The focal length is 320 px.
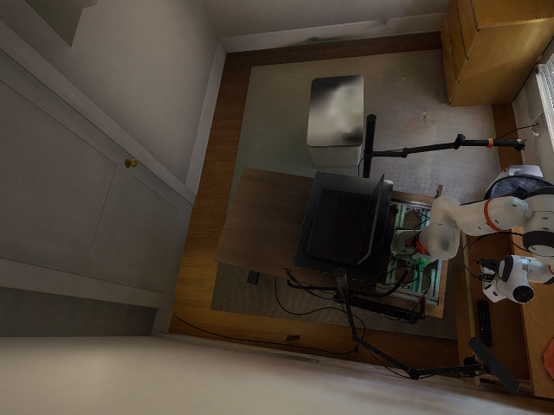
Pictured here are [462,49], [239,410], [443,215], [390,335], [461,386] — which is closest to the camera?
[239,410]

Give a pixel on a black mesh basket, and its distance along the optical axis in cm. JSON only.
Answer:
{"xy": [489, 190], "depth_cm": 192.9}

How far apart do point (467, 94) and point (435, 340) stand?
1.87 meters

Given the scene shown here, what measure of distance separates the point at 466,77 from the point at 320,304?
1.99 metres

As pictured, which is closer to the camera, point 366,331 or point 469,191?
point 366,331

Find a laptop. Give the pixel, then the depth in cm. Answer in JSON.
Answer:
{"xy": [343, 235], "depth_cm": 148.9}

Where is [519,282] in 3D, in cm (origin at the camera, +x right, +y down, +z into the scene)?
(91.8, 28.3, 119.7)

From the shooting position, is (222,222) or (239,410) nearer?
(239,410)

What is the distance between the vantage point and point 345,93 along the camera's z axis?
2.49 metres

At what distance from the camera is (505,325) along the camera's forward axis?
1.56 metres

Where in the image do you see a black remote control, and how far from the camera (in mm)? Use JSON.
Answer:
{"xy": [485, 305], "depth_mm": 1580}

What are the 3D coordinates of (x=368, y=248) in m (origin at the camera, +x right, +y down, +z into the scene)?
(0.355, 0.160, 1.230)

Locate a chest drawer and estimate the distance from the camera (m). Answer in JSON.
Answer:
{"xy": [454, 83], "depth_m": 2.467}

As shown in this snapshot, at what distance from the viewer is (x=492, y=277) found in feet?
4.57

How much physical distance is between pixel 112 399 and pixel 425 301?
128.3 cm

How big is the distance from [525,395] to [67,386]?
2.18 metres

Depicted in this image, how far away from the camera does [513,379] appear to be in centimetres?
95.8

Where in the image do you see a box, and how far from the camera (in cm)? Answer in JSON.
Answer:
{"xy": [335, 130], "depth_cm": 238.9}

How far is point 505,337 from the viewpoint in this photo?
153.7cm

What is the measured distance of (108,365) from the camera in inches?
41.21

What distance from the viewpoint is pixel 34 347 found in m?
1.20

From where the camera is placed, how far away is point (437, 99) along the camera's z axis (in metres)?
2.70
